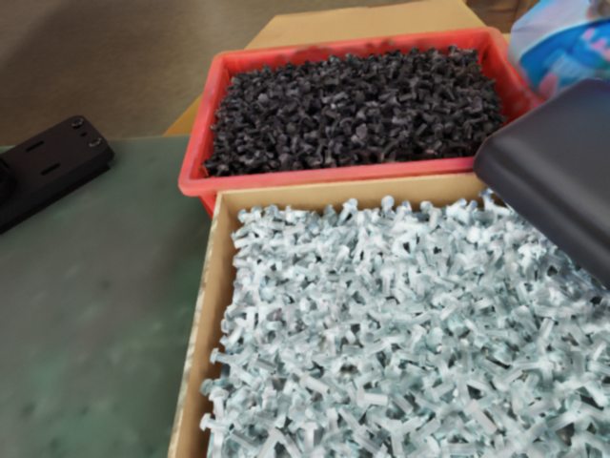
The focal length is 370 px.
Given 100 millimeters, is point (596, 285) nearer the camera than that?
No

Given 200 millimeters, is point (40, 256) nearer the camera than that?
No

Given 100 millimeters, is point (338, 314) nearer the camera than that?
No

Given 100 millimeters, is point (355, 181) nearer the camera than that?
No

Given 270 millimeters, is point (580, 67) nearer the camera than that?
Yes

Given 87 millimeters, is point (472, 91) nearer the camera than that?
No

Along the viewing direction, how far away is point (191, 278)? Reply in plain English.
225 millimeters, roughly.

